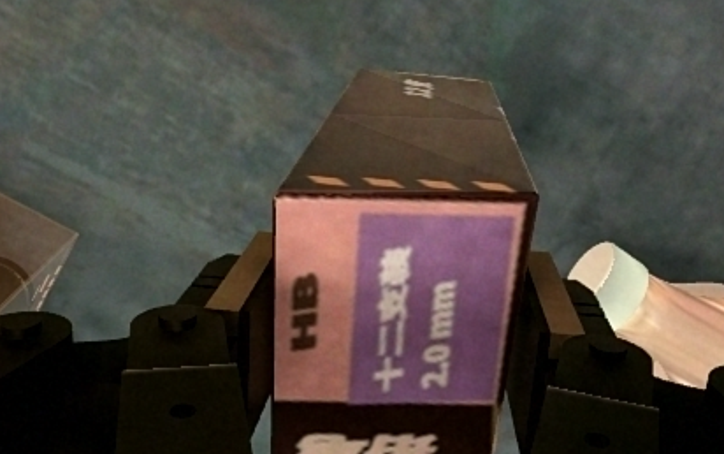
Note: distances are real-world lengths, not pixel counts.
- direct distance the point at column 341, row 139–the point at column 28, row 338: 3 inches
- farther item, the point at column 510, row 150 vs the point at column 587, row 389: the point at column 510, row 150
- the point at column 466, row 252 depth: 5 inches
